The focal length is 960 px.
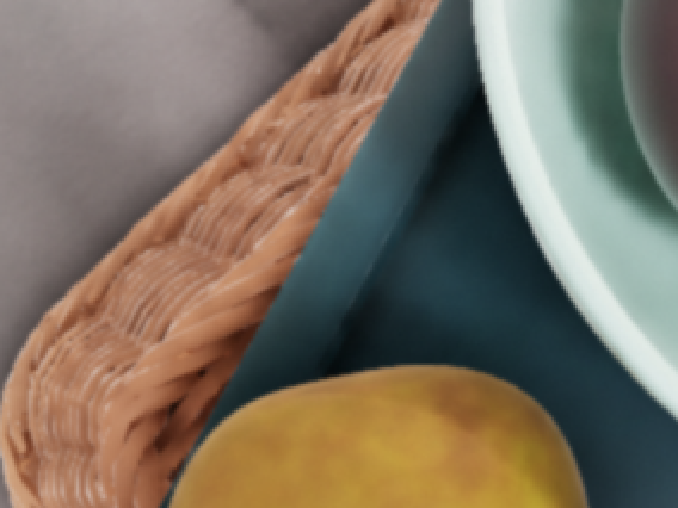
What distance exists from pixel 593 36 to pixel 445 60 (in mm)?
23

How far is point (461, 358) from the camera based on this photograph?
0.144m

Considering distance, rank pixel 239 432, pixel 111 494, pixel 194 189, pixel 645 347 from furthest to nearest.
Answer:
pixel 194 189
pixel 111 494
pixel 239 432
pixel 645 347

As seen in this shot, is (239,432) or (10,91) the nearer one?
(239,432)

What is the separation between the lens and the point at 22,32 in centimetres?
23.0

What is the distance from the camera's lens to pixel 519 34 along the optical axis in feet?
0.385

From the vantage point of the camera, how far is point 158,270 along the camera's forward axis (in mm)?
192

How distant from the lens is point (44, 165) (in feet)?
0.736

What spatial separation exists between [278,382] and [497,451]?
48 millimetres

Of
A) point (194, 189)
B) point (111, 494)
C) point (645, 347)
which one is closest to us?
point (645, 347)

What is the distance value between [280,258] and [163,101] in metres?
0.088

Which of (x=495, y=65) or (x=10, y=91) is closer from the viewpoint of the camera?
(x=495, y=65)

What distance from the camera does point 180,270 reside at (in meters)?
0.186

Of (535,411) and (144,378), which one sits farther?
(144,378)

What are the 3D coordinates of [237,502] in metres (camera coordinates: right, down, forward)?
(-0.010, 0.026, 0.099)

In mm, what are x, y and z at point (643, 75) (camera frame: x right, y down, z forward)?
(36, -21, 112)

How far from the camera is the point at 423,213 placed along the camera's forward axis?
14.9 cm

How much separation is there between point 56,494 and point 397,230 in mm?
91

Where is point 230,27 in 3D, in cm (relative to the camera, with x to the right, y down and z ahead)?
(-2.5, -5.3, 22.9)

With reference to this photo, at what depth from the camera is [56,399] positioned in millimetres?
187

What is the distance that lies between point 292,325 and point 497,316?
0.031 metres

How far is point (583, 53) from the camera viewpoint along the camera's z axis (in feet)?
0.451

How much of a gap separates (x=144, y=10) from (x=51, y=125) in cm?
3.4
